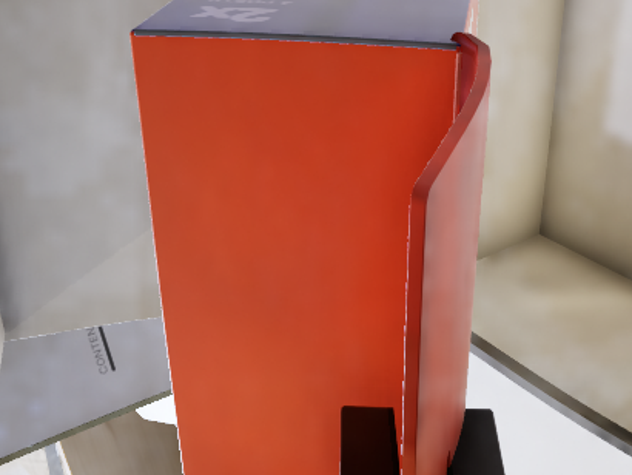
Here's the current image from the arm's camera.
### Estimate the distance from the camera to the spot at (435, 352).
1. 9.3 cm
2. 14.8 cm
1. 9.3 cm

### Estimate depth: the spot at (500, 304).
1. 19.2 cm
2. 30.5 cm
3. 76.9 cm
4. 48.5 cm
2. 30.5 cm

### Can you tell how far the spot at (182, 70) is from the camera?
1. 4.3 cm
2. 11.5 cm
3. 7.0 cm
2. 11.5 cm

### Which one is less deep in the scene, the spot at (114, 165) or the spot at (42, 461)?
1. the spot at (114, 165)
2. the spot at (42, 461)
1. the spot at (114, 165)

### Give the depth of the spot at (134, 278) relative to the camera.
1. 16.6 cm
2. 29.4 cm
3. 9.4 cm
2. 29.4 cm

